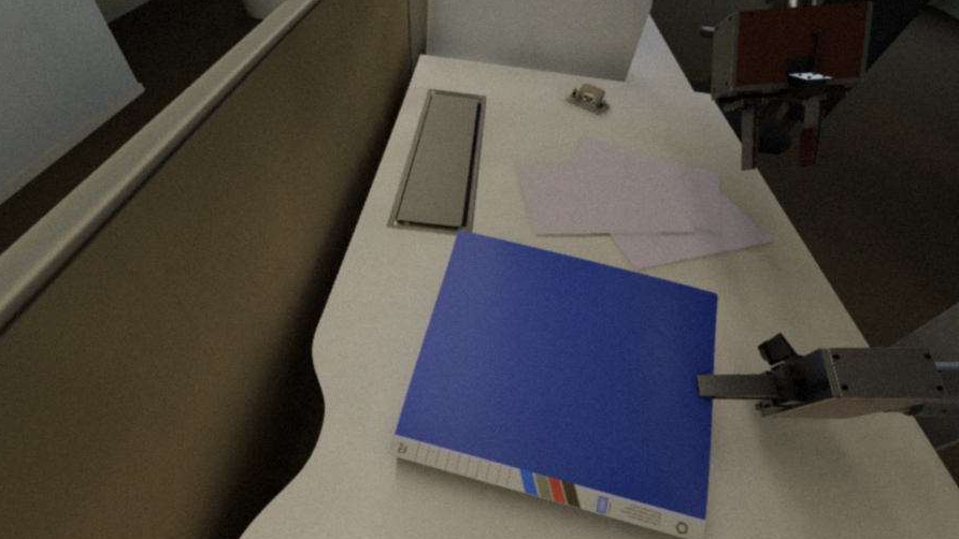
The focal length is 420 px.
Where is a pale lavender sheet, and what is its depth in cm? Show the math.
Pixel: (634, 191)
Opposite edges: (525, 198), (674, 198)
Apparent size = 674 − 525 = 149 px
True size ≈ 29.4 cm
Distance from the camera = focal length × true size / apparent size = 420 × 29.4 / 149 = 82.9 cm
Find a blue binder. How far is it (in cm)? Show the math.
Pixel: (545, 399)
Opposite edges: (424, 338), (711, 418)
Apparent size = √((711 − 424)² + (418 − 338)²) = 298 px
True size ≈ 31.2 cm
Distance from the camera = focal length × true size / apparent size = 420 × 31.2 / 298 = 44.0 cm
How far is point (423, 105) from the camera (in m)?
0.953
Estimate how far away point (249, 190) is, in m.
0.419
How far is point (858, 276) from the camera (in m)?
1.883
